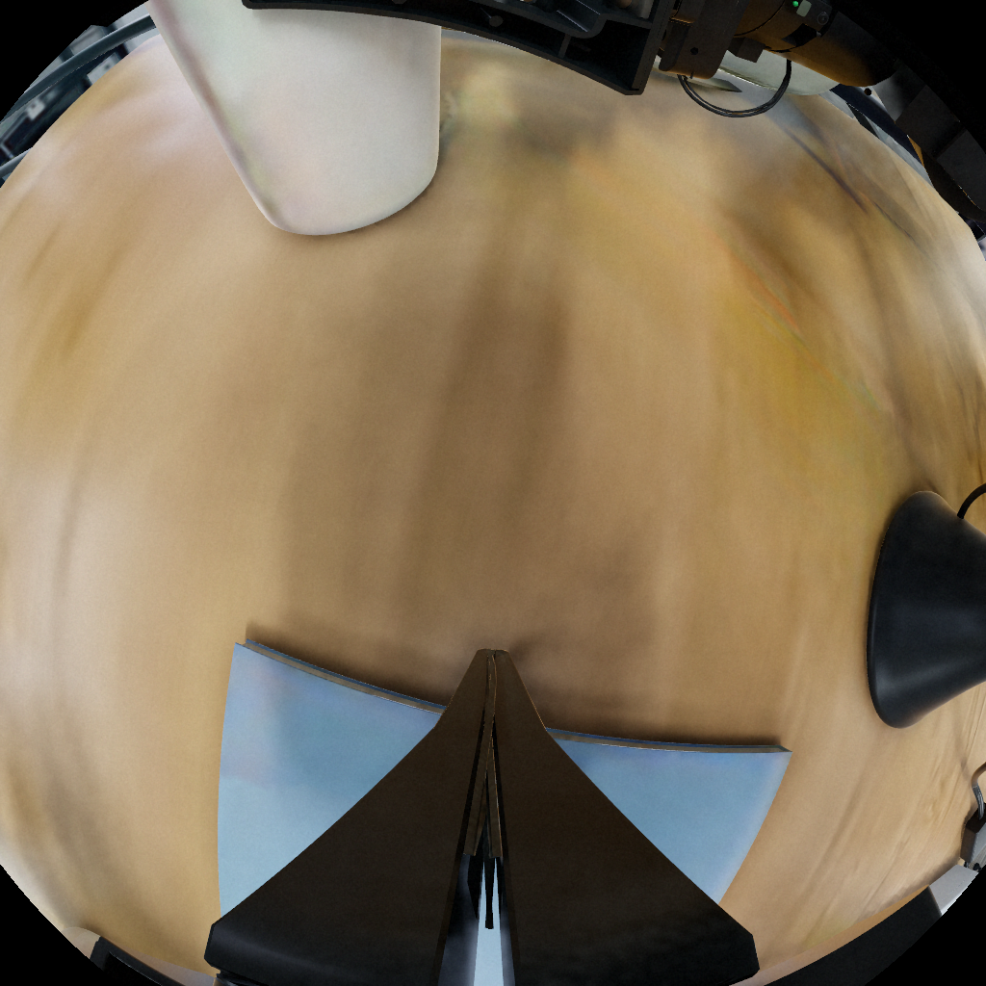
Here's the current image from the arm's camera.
<question>Is the spot at (331,321) less than 3 inches from the gripper's fingertips? (Y/N)</question>
<answer>N</answer>
<question>Sideways adjustment for the spot at (583,285)? Reply in plain English.</question>
<answer>Measured left/right from the fingertips, the spot at (583,285) sits 1.1 inches to the right.</answer>
<question>Checking alignment with the spot at (227,100): does the arm go left or right? Reply in plain English.</question>
<answer>In the photo, the spot at (227,100) is found to the left of the gripper.</answer>
<question>Along the gripper's axis, how far is the spot at (227,100) ahead of the jaws? Reply in plain English.</question>
<answer>Along the gripper's pointing direction, the spot at (227,100) lies ahead of the fingertips by 0.7 inches.</answer>
<question>remaining end effector advance to the spot at (583,285)? Reply in plain English.</question>
<answer>The forward distance from the fingertips along the approach axis to the spot at (583,285) is 2.5 inches.</answer>
